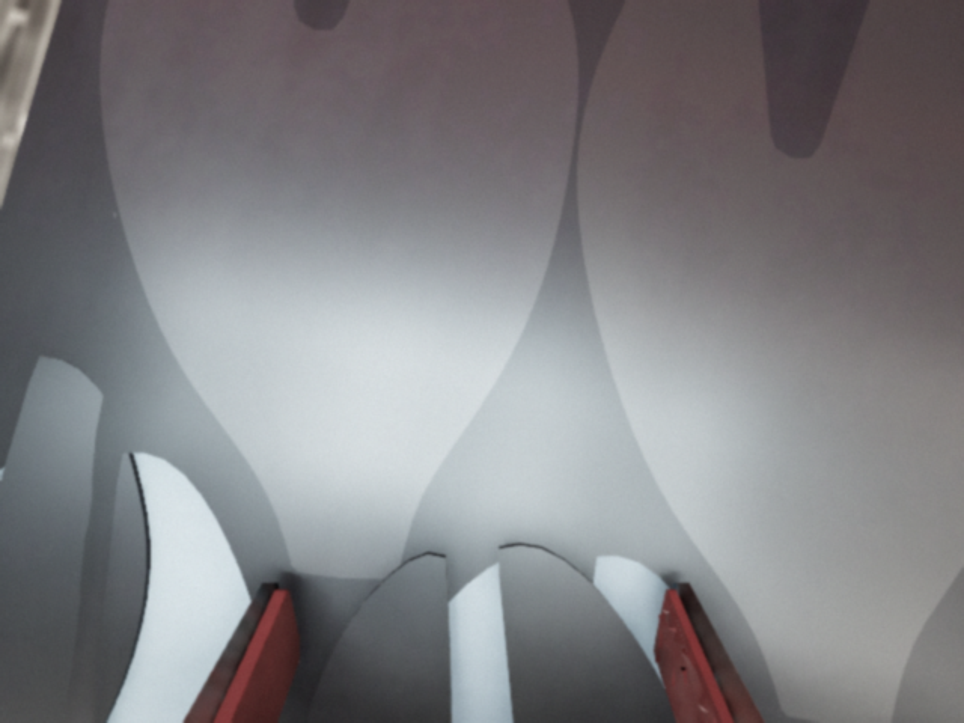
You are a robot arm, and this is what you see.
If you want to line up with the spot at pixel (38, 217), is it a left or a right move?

I'd say left.

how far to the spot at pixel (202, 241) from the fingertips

Looks like 11.3 cm.

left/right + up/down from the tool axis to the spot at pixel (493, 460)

The move is 0.4 cm to the right and 3.2 cm up.

